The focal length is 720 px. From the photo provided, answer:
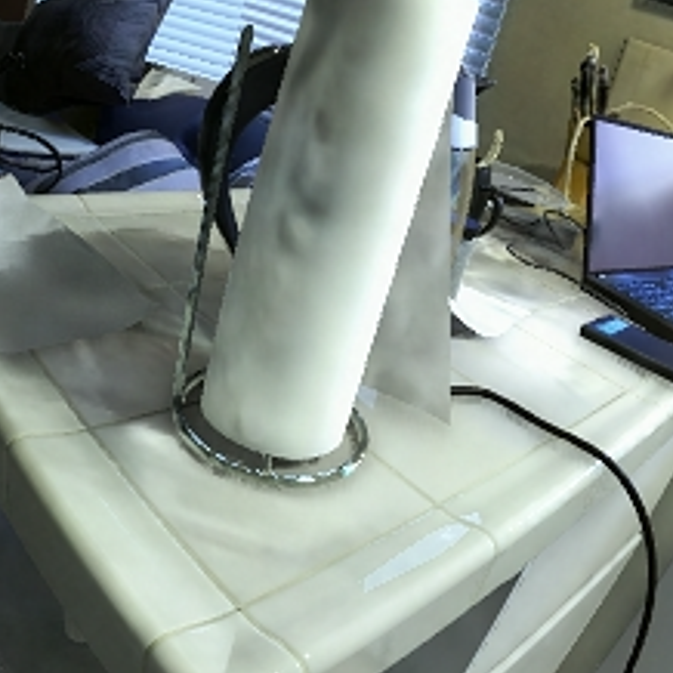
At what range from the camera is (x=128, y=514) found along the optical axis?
1.190ft

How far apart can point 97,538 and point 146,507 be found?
0.042 metres

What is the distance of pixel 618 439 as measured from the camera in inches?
21.58

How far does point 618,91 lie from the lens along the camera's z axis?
4.632 ft

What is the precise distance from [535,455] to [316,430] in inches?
7.24

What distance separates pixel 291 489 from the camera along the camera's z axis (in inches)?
16.44

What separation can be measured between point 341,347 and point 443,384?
0.126 metres

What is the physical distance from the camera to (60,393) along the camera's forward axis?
0.435 m

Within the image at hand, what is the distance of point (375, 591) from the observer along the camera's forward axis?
35.3 cm

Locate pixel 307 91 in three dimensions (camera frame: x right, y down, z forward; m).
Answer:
(-0.016, -0.119, 0.338)

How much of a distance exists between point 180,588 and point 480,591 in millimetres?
195

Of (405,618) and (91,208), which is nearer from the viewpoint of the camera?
(405,618)

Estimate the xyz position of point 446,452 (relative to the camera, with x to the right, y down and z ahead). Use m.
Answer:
(0.075, 0.081, 0.491)

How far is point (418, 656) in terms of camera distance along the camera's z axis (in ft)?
1.988

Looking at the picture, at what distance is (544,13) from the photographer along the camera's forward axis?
150.7 centimetres

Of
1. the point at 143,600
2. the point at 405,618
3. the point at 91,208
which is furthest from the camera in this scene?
the point at 91,208
